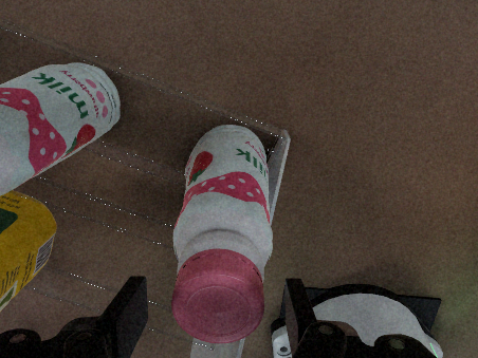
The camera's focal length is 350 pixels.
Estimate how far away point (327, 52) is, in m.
0.297
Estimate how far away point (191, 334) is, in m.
0.154
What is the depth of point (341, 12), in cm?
28.5
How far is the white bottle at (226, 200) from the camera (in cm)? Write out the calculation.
True span: about 5.4 cm
Opposite edges: (184, 197), (269, 205)
Span in the image = sqrt((269 - 184)^2 + (205 - 197)^2) = 85 px
Distance from the camera = focal length * true span / span in the image = 350 * 5.4 / 85 = 22.2 cm
